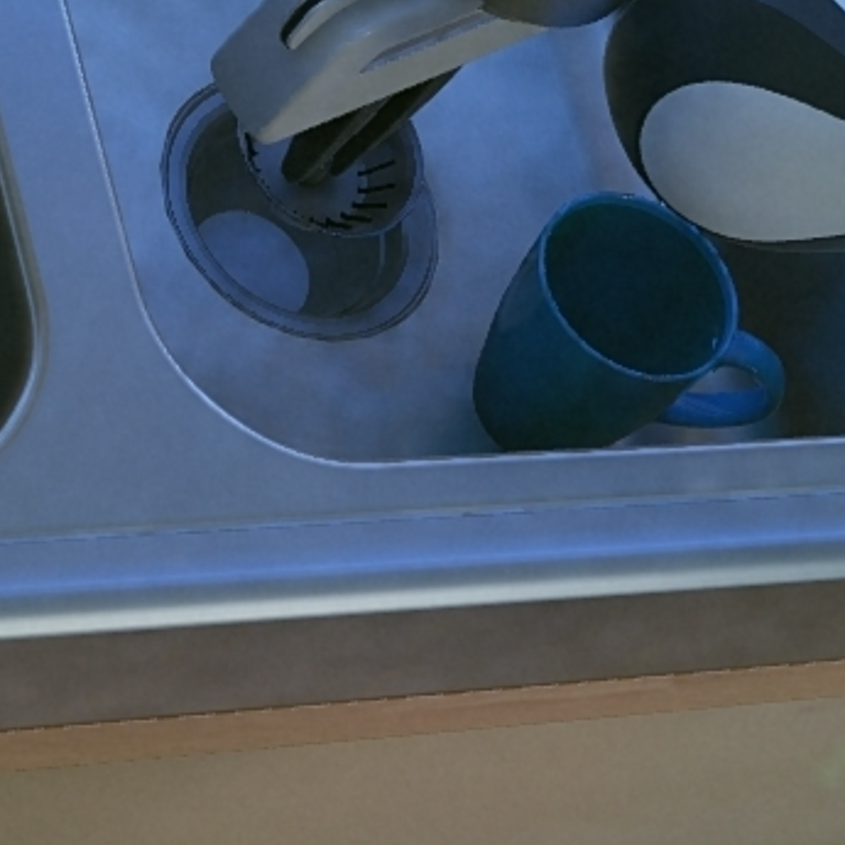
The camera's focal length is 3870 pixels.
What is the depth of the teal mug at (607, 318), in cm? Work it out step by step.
True size ≈ 9.4 cm
Endpoints: (485, 338), (737, 298)
Size in pixels = √((737 - 485)² + (338 - 298)²) = 255 px
Distance = focal length · true size / size in pixels = 3870 · 9.4 / 255 = 142.7 cm
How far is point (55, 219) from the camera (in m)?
1.18
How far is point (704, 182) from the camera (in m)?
1.19
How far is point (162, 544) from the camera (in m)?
1.15
